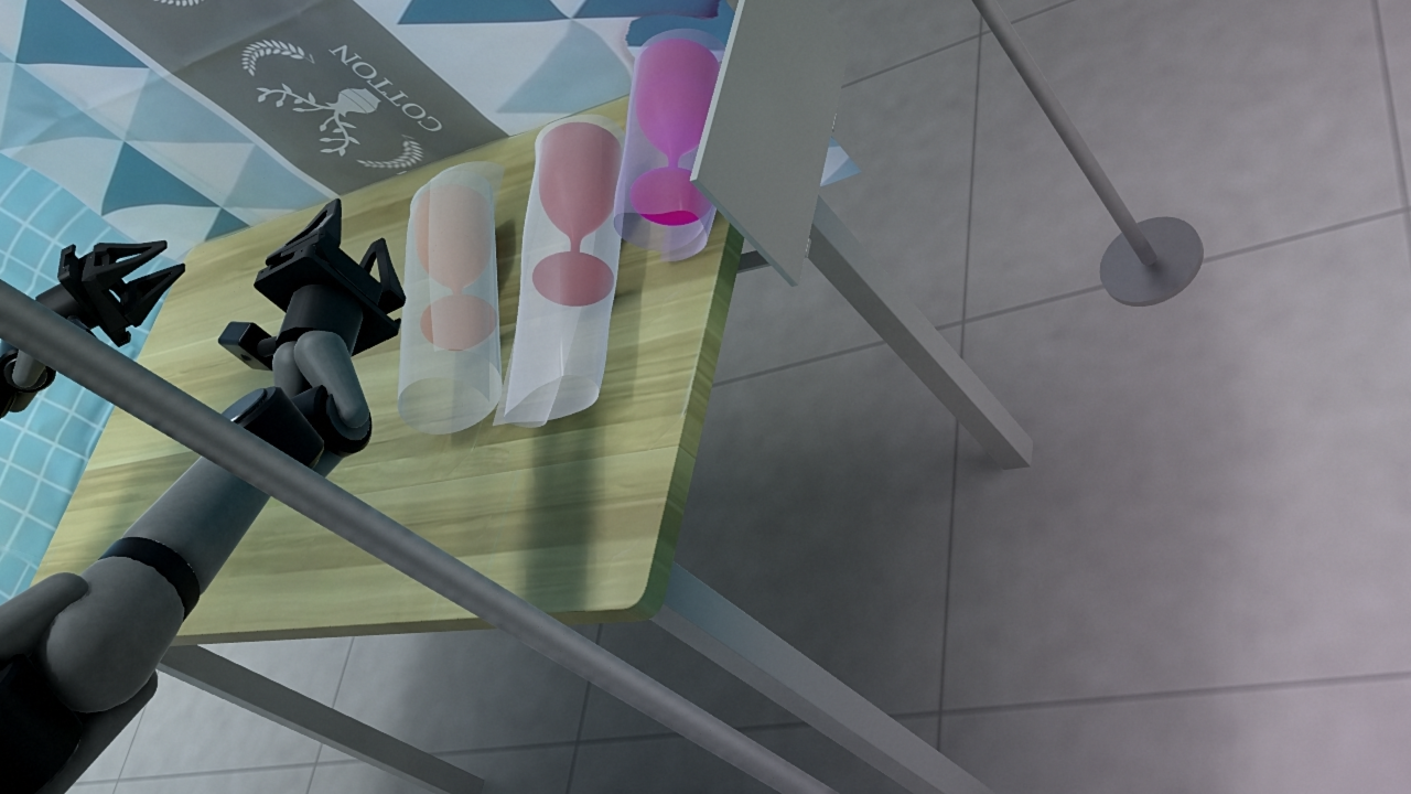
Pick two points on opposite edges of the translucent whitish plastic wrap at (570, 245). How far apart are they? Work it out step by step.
Real span ~ 31.1 cm
Edges: (544, 423), (591, 113)
Apparent span = sqrt((591 - 544)**2 + (423 - 113)**2) = 314 px
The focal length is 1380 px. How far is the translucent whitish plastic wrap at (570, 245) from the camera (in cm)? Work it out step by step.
Depth = focal length * real span / apparent span = 1380 * 31.1 / 314 = 136.7 cm
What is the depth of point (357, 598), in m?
1.284
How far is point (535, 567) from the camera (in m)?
1.159
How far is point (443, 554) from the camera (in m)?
0.770
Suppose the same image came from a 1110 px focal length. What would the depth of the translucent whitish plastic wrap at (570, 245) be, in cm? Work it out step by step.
Depth = focal length * real span / apparent span = 1110 * 31.1 / 314 = 109.9 cm
